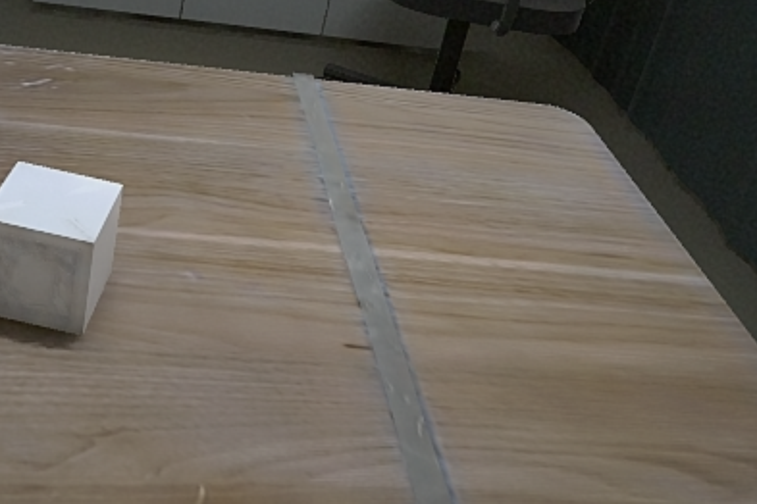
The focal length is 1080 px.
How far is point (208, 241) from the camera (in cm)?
59.3
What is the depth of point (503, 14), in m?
2.171
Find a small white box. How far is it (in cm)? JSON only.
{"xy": [33, 231], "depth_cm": 48.4}
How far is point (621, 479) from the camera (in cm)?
48.5
